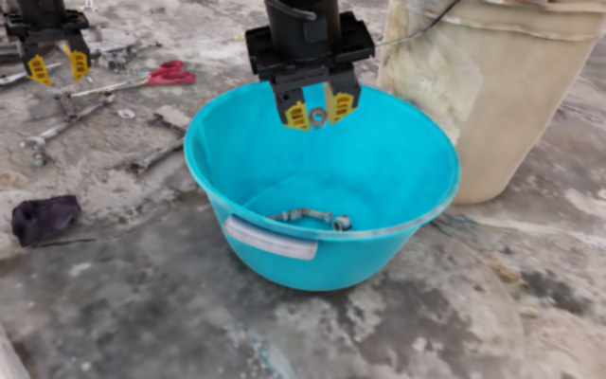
(1) How much distance separates the camera from the small grey nut at [317, 123]? (Unit: centimeters)
Solution: 43.8 cm
(2) What is the depth value of the dark purple cloth at [32, 218]? (Unit: centimeters)
Solution: 50.7 cm
(3) Work out how far the bolt at [311, 212] is from the long grey combination wrench at [41, 142]. (Unit: centimeters)
Solution: 39.9 cm
(4) Find the depth of pixel [483, 169]. (Unit: centimeters)
Solution: 57.5 cm
(5) Let me know whether the long grey combination wrench at [41, 142] is farther from the camera than 40 cm. Reply YES or NO.
Solution: YES
(6) I want to know how far the red-handled scissors at [159, 77] is from the camera. (Unit: centimeters)
Solution: 80.2 cm
(7) How far do you reckon the red-handled scissors at [159, 77] is from the dark purple cloth at [32, 218]? (Unit: centimeters)
Solution: 38.2 cm
